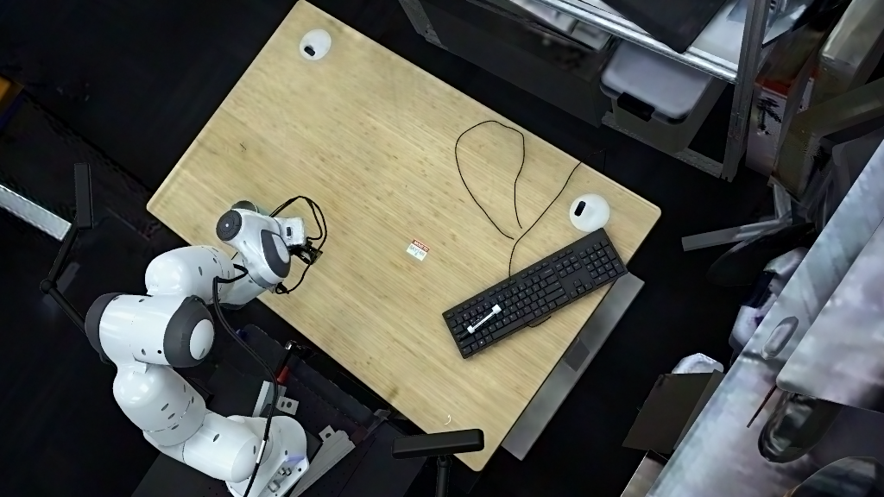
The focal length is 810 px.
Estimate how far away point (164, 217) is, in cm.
230.9
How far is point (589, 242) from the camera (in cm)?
193.6
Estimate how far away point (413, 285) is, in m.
2.052
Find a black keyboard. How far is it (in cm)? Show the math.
Location: (532, 300)
Edge pixels: (453, 337), (617, 251)
Size in pixels = sqrt((617 - 453)**2 + (337 - 251)**2) = 185 px
Real size ~ 44.2 cm
Distance = focal length * real size / size in pixels = 810 * 44.2 / 185 = 193.5 cm
